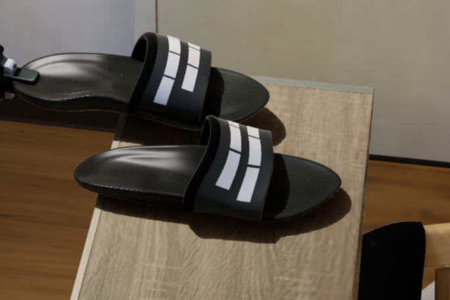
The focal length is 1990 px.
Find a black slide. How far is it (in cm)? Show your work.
Location: (156, 73)
Endpoints: (31, 61), (268, 94)
Size in pixels = sqrt((268 - 31)^2 + (94 - 61)^2) = 239 px
Physical size ≈ 28.5 cm
Depth = focal length * physical size / size in pixels = 1990 * 28.5 / 239 = 237.3 cm
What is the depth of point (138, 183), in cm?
221.6
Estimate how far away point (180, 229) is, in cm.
219.4
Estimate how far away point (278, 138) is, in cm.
233.5
